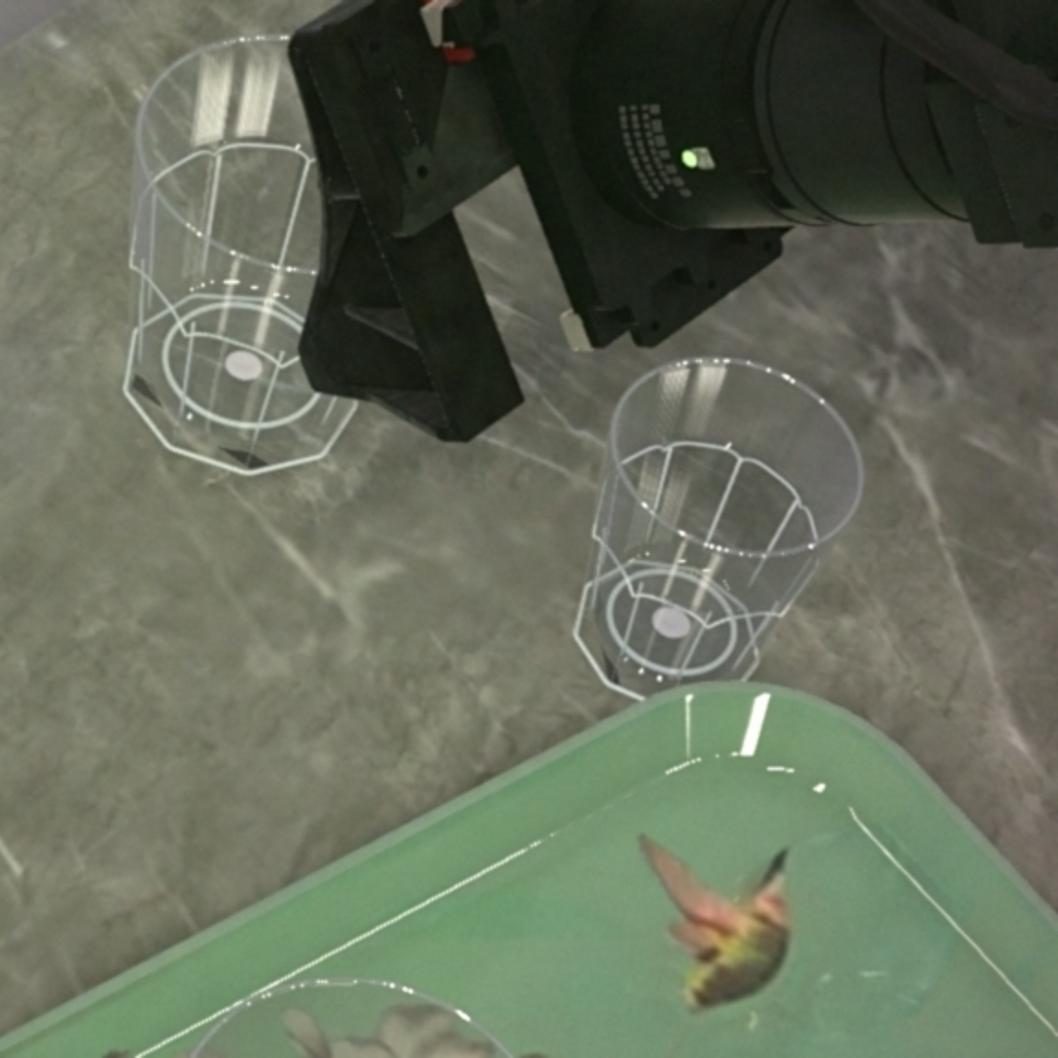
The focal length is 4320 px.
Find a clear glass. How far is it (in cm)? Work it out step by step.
Pixel: (706, 544)
Endpoints: (593, 509), (828, 557)
Apparent size = √((828 − 593)² + (557 − 509)²) = 240 px
Actual size ≈ 5.9 cm
Depth = focal length × actual size ÷ apparent size = 4320 × 5.9 ÷ 240 = 106.2 cm
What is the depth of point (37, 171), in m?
1.189
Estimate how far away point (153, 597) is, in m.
1.101
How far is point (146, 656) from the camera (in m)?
1.089
